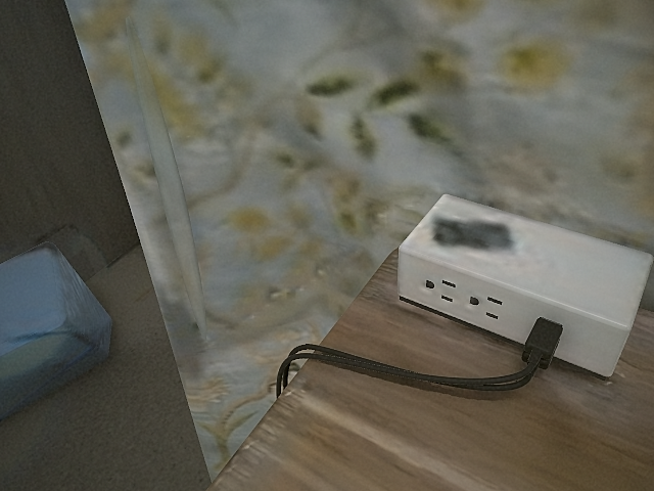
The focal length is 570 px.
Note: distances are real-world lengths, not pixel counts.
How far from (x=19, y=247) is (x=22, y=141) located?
280 mm

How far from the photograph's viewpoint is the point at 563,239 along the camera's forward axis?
1.187 ft

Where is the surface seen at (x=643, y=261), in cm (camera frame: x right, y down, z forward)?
(19.0, 0.9, 34.3)

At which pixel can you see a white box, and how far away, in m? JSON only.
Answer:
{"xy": [524, 274], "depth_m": 0.339}

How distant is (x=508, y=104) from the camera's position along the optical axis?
1.074ft

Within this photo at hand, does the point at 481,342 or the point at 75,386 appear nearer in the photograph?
the point at 481,342

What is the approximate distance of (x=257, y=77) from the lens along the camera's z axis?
1.339 feet

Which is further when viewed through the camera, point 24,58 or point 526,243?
point 24,58

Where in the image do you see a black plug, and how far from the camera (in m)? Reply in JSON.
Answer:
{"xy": [542, 346], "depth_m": 0.313}

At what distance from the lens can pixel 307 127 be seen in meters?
0.433

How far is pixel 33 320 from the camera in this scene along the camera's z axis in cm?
107.0

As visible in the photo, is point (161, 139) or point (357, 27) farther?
point (161, 139)

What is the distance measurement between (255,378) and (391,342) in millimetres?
283

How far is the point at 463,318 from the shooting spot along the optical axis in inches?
14.48

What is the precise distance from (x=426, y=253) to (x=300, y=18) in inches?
6.70

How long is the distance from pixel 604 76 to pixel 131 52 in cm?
29.3

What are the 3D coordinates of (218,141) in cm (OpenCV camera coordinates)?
(-8.5, -8.1, 44.5)

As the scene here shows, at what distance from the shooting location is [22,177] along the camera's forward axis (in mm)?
1459

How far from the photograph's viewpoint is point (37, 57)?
1.398 m
